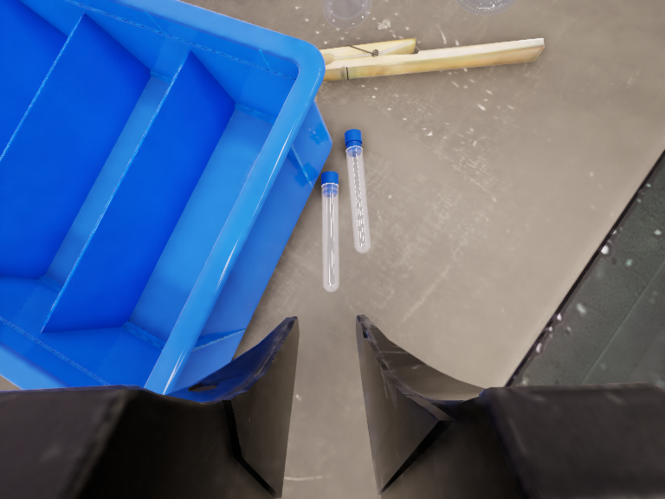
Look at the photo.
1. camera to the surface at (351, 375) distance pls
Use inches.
about 7.6 in
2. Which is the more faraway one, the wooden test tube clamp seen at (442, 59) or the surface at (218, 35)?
the wooden test tube clamp seen at (442, 59)
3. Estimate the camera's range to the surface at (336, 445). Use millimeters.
about 188 mm
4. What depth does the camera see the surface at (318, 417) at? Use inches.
about 7.6 in
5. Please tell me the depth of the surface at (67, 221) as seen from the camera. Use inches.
about 8.7 in
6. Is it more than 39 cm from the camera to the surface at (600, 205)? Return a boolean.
false
